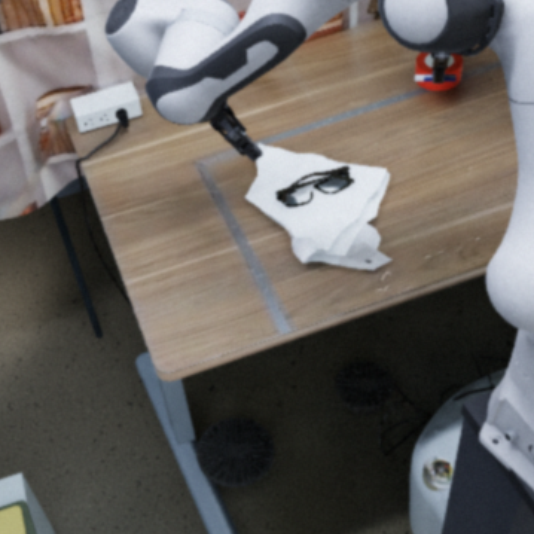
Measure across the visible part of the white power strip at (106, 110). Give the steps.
Real span: about 13.5 cm
Edge pixels: (75, 119), (139, 101)
Apparent span = sqrt((139 - 75)^2 + (119 - 101)^2) = 66 px
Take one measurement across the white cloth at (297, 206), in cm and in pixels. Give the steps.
Real span: about 22.7 cm
Edge pixels: (245, 196), (369, 220)
Apparent span = sqrt((369 - 245)^2 + (220 - 196)^2) = 126 px
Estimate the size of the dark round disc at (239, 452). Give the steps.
Real span: about 19.7 cm
Edge pixels: (196, 452), (275, 452)
Apparent span = 275 - 196 = 79 px
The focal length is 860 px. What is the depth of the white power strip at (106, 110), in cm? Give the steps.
Distance from the camera = focal length * real span / apparent span = 860 * 13.5 / 66 = 175.9 cm
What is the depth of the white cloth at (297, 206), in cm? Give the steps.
Distance from the camera = focal length * real span / apparent span = 860 * 22.7 / 126 = 154.9 cm
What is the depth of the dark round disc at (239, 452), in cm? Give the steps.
Distance from the camera = focal length * real span / apparent span = 860 * 19.7 / 79 = 214.5 cm
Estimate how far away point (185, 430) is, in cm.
217.2
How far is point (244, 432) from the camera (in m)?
2.179
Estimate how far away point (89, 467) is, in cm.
224.3
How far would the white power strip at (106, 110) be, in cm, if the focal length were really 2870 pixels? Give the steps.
Distance from the camera = focal length * real span / apparent span = 2870 * 13.5 / 66 = 587.0 cm
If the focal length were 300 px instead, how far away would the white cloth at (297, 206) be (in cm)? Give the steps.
Distance from the camera = focal length * real span / apparent span = 300 * 22.7 / 126 = 54.0 cm
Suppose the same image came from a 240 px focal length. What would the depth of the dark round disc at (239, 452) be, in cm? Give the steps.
Distance from the camera = focal length * real span / apparent span = 240 * 19.7 / 79 = 59.8 cm
